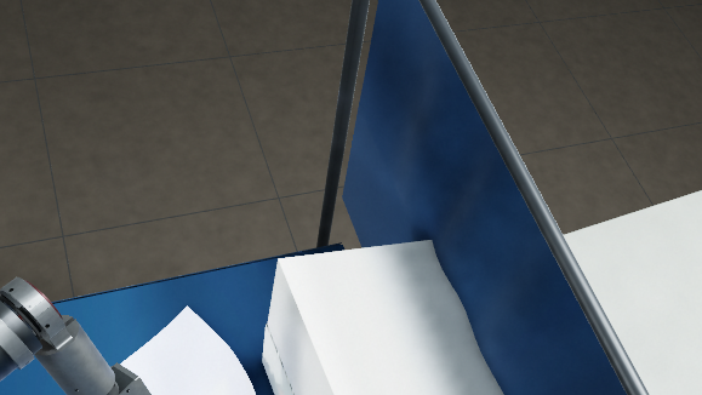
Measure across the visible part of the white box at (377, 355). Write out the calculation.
True span ~ 23.8 cm
Edge pixels: (292, 388), (469, 320)
Apparent span = sqrt((469 - 292)**2 + (388 - 320)**2) = 190 px
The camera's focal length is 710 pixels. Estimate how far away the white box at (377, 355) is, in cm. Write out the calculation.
Distance = focal length * true span / apparent span = 710 * 23.8 / 190 = 88.9 cm
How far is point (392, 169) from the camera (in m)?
0.994
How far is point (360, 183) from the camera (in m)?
1.142
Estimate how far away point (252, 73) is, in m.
2.367
